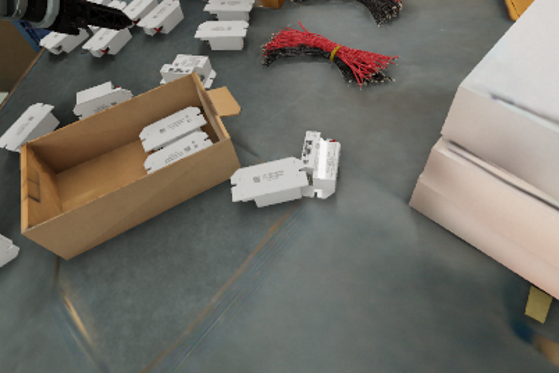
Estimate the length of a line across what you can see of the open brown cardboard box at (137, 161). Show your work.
True size: about 22.8 cm
Edge pixels: (21, 212), (223, 125)
Size in pixels = sqrt((223 - 21)^2 + (212 - 125)^2) = 220 px
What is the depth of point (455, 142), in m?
0.288
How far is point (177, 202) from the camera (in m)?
0.420
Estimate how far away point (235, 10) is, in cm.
59.2
